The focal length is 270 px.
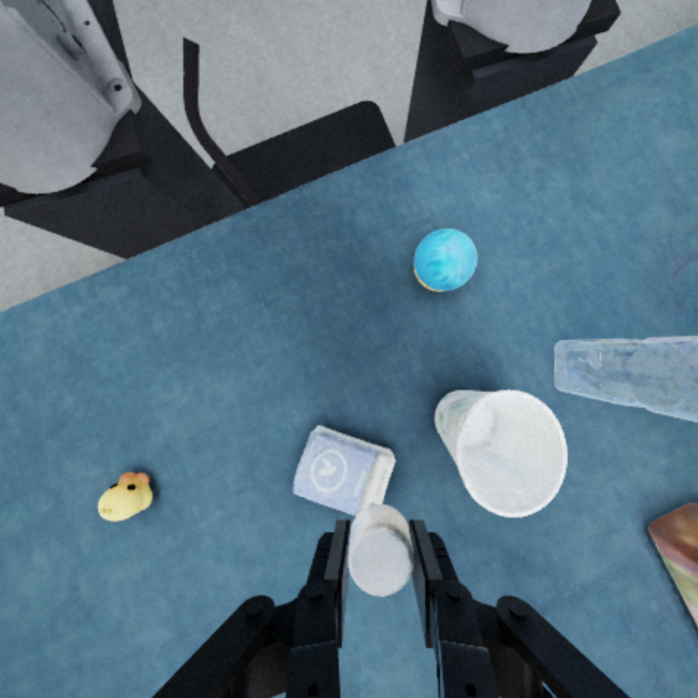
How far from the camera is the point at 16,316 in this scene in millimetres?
288

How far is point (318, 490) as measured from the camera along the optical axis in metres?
0.243

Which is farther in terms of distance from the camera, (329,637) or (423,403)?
(423,403)

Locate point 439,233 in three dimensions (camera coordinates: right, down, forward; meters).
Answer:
(0.074, -0.093, 0.200)

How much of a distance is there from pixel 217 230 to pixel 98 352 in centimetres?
15.9

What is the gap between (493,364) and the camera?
24.9 centimetres

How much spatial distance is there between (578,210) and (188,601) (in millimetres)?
509

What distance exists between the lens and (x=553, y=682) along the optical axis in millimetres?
74

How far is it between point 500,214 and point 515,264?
5.2 centimetres

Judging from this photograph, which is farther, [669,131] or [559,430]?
[669,131]

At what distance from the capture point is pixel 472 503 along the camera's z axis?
0.831 feet

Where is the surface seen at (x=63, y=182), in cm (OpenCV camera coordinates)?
(-26.6, -16.2, 26.7)

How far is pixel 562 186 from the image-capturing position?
23.8 cm

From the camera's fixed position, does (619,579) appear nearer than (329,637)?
No

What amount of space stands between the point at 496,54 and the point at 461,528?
462 millimetres

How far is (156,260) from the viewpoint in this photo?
0.275 metres

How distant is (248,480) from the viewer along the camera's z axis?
0.889 ft

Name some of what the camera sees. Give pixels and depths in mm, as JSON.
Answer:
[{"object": "blue ball", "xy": [455, 266], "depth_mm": 195}, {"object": "yellow duck", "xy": [125, 500], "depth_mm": 253}]
